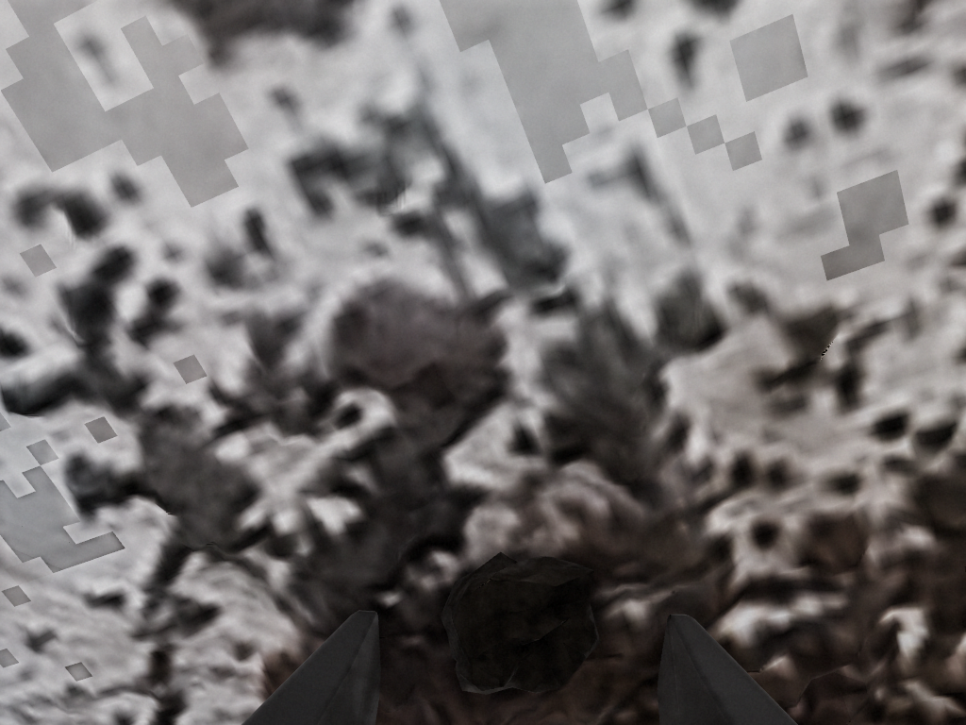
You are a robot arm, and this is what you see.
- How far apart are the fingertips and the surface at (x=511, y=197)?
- 0.061 m
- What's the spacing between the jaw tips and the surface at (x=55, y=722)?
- 0.083 m
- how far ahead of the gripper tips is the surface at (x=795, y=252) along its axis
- 0.008 m
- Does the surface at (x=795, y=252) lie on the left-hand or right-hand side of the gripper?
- right
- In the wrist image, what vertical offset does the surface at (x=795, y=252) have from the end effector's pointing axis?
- up: 0.055 m
